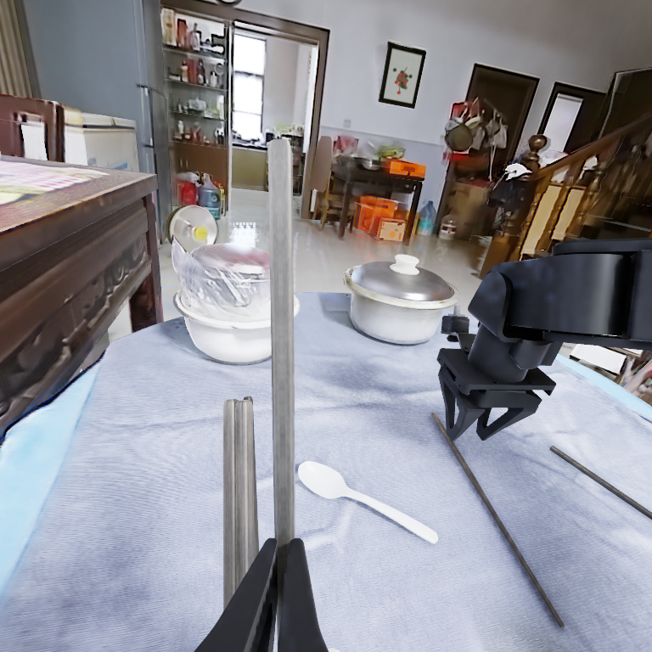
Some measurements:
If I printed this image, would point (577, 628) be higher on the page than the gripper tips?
No.
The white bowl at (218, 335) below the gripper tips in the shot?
No.
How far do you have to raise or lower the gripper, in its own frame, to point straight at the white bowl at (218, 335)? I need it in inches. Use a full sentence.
The gripper's vertical error to the white bowl at (218, 335), expressed in its own frame, is 3.0 inches down.
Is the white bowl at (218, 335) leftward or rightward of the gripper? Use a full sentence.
With the gripper as reference, the white bowl at (218, 335) sits to the left.
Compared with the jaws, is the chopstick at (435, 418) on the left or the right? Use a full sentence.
For alignment with the chopstick at (435, 418), the direction of travel is right.
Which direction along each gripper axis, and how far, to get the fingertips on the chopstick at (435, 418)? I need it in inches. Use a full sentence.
Measured from the fingertips in the gripper's own frame, the chopstick at (435, 418) lies 6.4 inches right, 7.0 inches down and 13.5 inches forward.
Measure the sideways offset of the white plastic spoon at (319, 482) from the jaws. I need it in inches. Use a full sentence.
To line the gripper up with the white plastic spoon at (319, 482), it needs to move 0.2 inches right.
